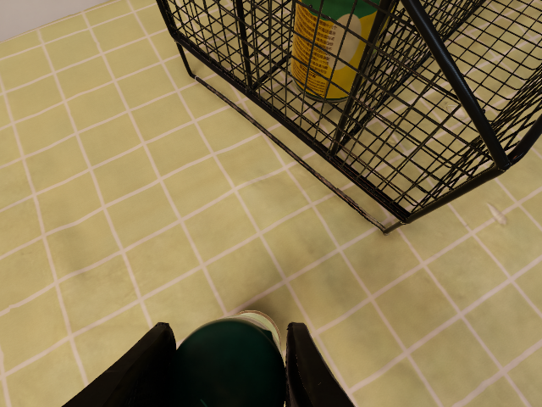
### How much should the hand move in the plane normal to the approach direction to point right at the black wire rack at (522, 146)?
10 centimeters right, 7 centimeters up

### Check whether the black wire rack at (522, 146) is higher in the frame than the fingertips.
yes

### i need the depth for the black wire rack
approximately 10 centimeters

